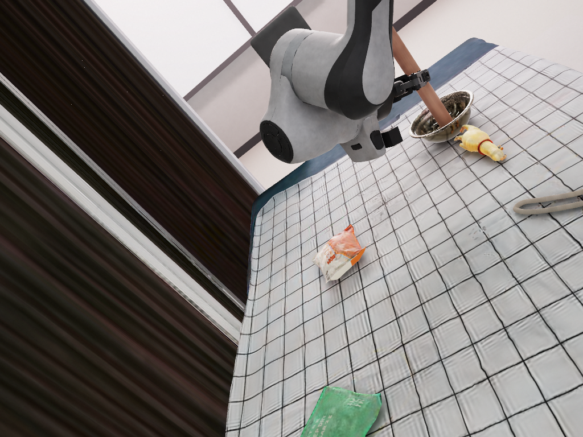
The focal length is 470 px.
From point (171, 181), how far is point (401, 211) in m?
0.857

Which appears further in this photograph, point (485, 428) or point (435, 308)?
point (435, 308)

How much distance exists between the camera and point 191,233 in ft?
4.684

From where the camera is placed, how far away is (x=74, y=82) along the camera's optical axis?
131.4cm

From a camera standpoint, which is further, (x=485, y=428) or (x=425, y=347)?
(x=425, y=347)

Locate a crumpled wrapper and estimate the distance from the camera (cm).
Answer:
[340, 251], 77.4 cm

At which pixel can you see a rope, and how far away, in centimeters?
(545, 210), 57.9 centimeters

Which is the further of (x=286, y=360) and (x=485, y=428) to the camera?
(x=286, y=360)

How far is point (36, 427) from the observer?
515mm

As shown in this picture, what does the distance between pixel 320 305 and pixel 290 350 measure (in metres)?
0.086

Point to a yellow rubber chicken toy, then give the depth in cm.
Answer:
[483,141], 74.9 cm

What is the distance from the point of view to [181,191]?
57.68 inches

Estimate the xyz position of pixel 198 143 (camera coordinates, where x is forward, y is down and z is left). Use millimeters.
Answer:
(1616, -257, 320)

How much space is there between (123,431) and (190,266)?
64.5 centimetres

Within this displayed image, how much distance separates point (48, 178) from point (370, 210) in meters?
0.568

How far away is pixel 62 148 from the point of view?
41.31 inches

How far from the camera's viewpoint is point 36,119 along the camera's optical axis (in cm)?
112.2

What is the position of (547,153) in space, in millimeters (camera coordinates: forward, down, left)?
(663, -92, -361)

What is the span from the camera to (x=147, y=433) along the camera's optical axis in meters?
0.635

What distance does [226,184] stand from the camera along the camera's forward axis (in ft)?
5.400
